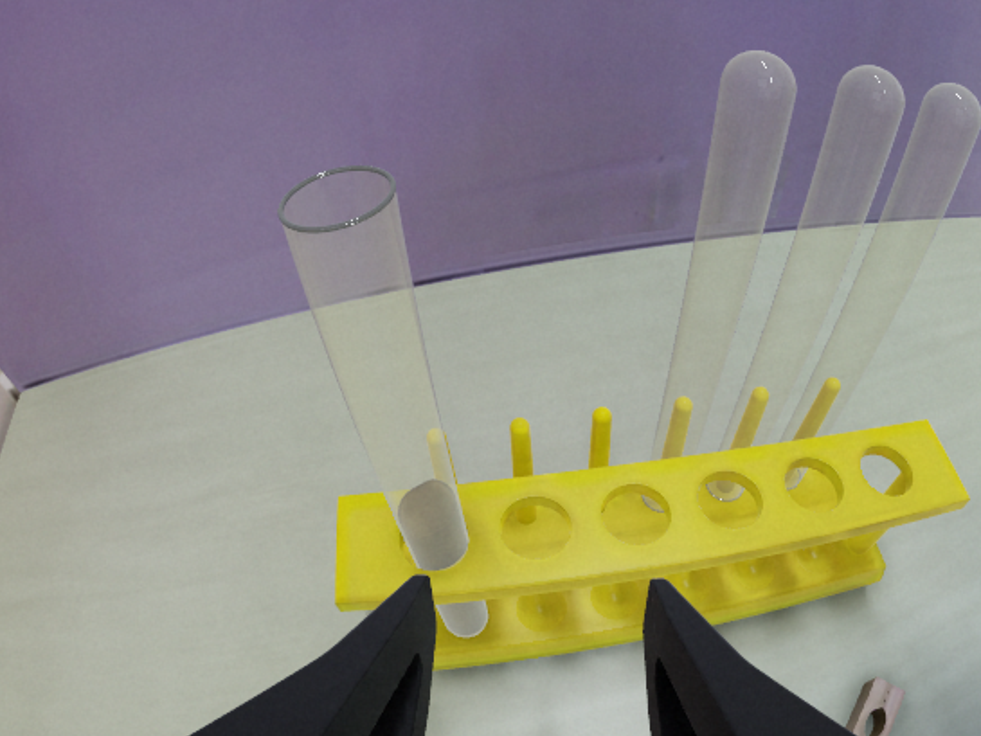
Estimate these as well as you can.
Question: Relative to my gripper, is the spot at (810, 679) on the left or the right?
Answer: right

Question: Tell me the sideways distance I'd have to cover to line up with the clear empty test tube seen at (733, 247). Report lengths in cm.
Answer: right 5.2 centimetres

Question: what's the forward distance to the clear empty test tube seen at (733, 247) from the fingertips along the tool axis
Report lengths in cm.
Answer: 7.7 centimetres

Question: Give me the in-plane correction for aiming the gripper at the clear test tube seen at (409, 447). Report lengths in cm.
Answer: left 2.8 centimetres / up 1.8 centimetres

Question: Would the gripper still be short of the wooden test tube holder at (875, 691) after advancing 10 centimetres in the direction it points?
Answer: nope

Question: what's the in-plane offset to the wooden test tube holder from the tool tip's line
Report lengths in cm.
Answer: right 14.4 centimetres / down 12.8 centimetres

Question: How far ahead of the fingertips is the spot at (225, 605), measured along the gripper's pointing direction, in cm?
Answer: 10.3 centimetres

Question: Report fingertip-to-spot at (679, 245) range. Report lengths in cm.
Answer: 36.7 centimetres

